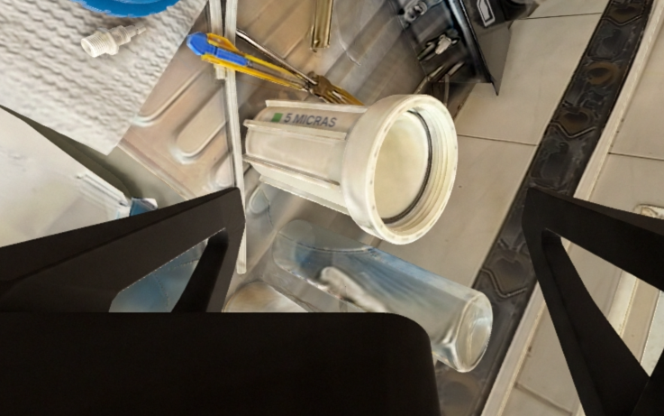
Input: How far is the point at x=434, y=62 from where the picture was taken?
1) 1018 millimetres
2) 3892 millimetres
3) 1990 millimetres
4) 520 millimetres
Output: 4)
Input: How far is the point at x=312, y=41 from where the picture was taken?
1) 595 millimetres
2) 287 millimetres
3) 199 millimetres
4) 413 millimetres
Output: 4)
Input: How far is the white filter housing at x=386, y=152 from where the picture was taken?
1) 362 millimetres
2) 185 millimetres
Output: 1)
Input: How far is the point at x=268, y=152 from where the picture was taken?
1) 364 millimetres
2) 51 millimetres
3) 189 millimetres
4) 99 millimetres
Output: 1)
Input: How far is the point at x=4, y=203 from where the picture was taken?
1) 116 millimetres
2) 180 millimetres
3) 280 millimetres
4) 434 millimetres
Output: 4)
Input: How far is the point at x=395, y=177 from where the picture was taken?
1) 183 millimetres
2) 354 millimetres
3) 685 millimetres
Output: 2)
Input: Can you measure the point at x=208, y=202 to the white filter housing at x=386, y=152?
1) 944 millimetres
2) 510 millimetres
3) 275 millimetres
4) 149 millimetres
Output: 3)
Input: How far is the point at x=4, y=203 located from the point at x=434, y=62?
1) 235 millimetres
2) 50 millimetres
3) 511 millimetres
4) 108 millimetres
Output: 3)
